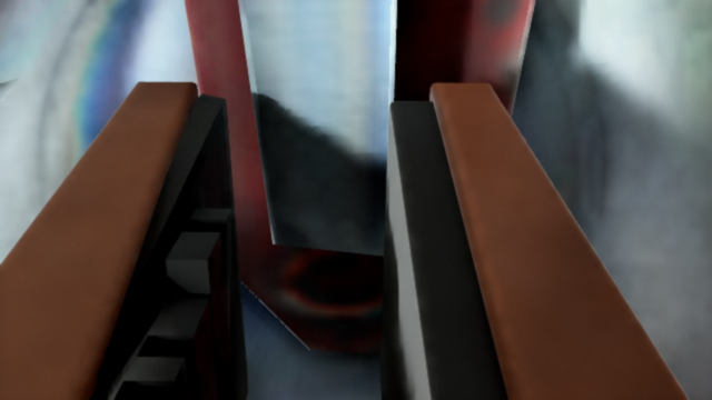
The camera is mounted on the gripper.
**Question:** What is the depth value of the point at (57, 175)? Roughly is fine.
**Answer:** 4 inches

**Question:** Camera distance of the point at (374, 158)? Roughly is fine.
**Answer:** 3 inches

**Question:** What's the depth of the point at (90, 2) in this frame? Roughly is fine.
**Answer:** 4 inches

